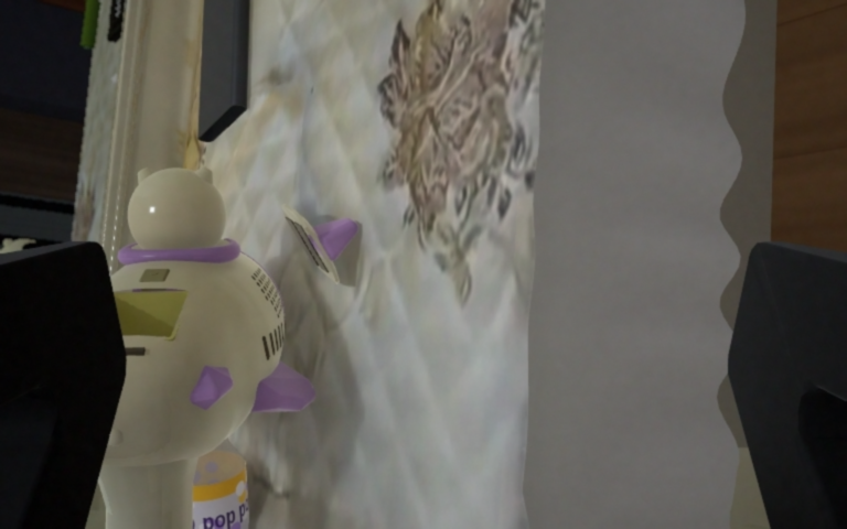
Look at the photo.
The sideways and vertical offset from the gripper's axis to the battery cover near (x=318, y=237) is 1.7 inches left and 4.5 inches down.
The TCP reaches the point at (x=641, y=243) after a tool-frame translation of 3.1 inches right, 3.8 inches down and 7.9 inches forward.
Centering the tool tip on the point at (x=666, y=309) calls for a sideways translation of 3.6 inches right.
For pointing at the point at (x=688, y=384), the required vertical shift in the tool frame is down.
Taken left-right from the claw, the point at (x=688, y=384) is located 4.0 inches right.
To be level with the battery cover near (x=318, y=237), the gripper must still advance 9.4 inches.
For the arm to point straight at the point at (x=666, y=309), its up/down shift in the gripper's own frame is 4.9 inches down.
